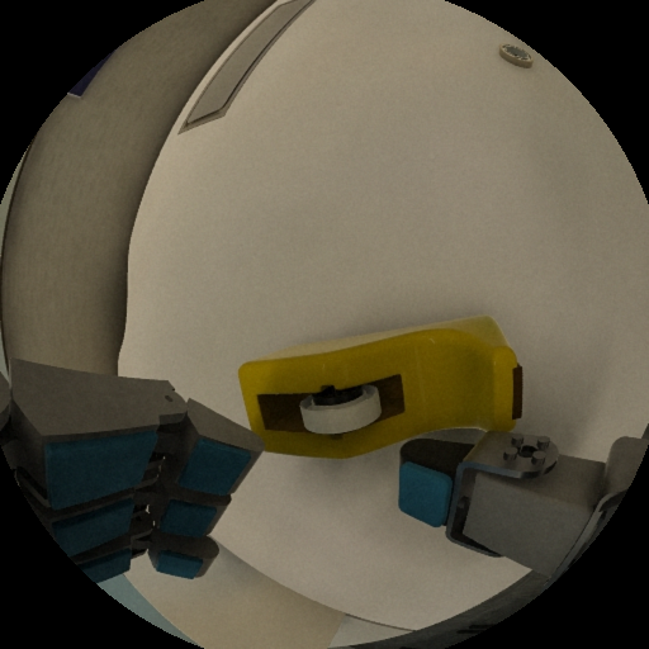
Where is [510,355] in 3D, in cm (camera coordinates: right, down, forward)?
(7.2, 1.2, 7.3)

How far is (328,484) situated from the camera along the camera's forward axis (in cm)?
18.2

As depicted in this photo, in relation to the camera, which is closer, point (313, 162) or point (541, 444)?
point (541, 444)

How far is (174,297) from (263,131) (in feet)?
0.723

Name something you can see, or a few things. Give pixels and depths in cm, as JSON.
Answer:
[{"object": "grey cable port cover lid", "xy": [213, 99], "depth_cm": 23.0}]

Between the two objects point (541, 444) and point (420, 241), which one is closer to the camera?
point (541, 444)

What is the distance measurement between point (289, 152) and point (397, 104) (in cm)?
11.0

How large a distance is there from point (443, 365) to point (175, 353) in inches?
11.33

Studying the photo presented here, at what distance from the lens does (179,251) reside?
247 mm

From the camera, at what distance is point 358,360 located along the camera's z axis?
0.108m

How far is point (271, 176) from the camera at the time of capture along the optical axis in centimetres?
18.9

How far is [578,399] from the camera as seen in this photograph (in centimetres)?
9.8

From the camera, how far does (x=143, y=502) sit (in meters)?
0.053

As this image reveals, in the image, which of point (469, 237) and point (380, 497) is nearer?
point (469, 237)

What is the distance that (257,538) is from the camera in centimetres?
23.3

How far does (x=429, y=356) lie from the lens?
0.114 meters

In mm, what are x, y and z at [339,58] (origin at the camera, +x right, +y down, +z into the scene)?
(17, -309, 151)

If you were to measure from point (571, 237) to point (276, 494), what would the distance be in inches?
13.96
